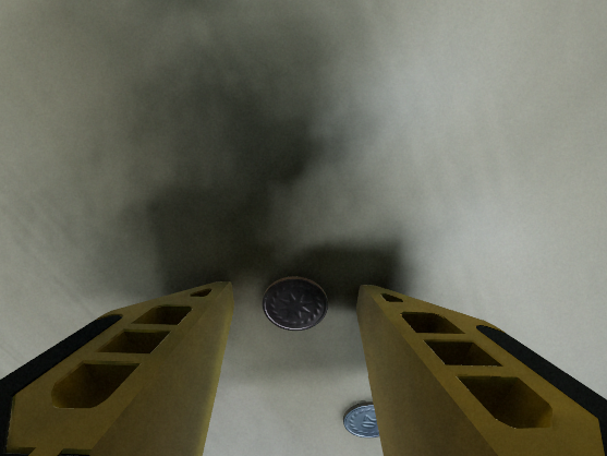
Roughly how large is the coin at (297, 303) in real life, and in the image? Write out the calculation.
True size ≈ 2.4 cm
Edge pixels: (262, 303), (328, 303)
Apparent size = 328 - 262 = 66 px
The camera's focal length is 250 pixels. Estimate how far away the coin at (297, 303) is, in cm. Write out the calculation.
Distance from the camera = focal length * true size / apparent size = 250 * 2.4 / 66 = 9.1 cm
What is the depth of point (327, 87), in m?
0.069
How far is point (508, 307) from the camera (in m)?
0.094
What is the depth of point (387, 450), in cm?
6.8
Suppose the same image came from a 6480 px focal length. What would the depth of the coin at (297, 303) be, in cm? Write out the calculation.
Distance from the camera = focal length * true size / apparent size = 6480 * 2.4 / 66 = 235.6 cm
